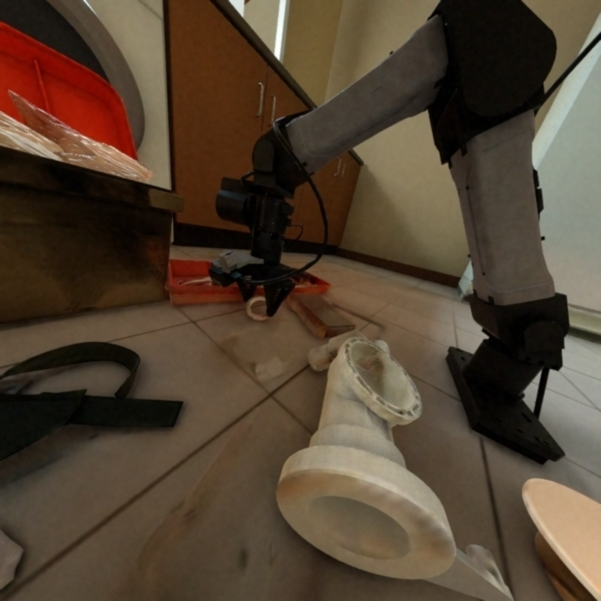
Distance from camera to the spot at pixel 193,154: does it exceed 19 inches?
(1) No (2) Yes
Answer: 2
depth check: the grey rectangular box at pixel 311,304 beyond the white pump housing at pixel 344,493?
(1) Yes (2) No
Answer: 1
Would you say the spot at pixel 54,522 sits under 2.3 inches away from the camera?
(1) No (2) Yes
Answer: 1
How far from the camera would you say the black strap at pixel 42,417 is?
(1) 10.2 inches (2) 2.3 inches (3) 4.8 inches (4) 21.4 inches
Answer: 3
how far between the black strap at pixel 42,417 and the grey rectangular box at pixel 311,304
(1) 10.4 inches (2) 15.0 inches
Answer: 2
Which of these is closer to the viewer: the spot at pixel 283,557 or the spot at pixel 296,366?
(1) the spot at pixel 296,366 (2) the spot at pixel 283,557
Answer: 2
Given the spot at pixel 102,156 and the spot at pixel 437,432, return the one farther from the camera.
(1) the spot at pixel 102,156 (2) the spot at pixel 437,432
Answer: 1
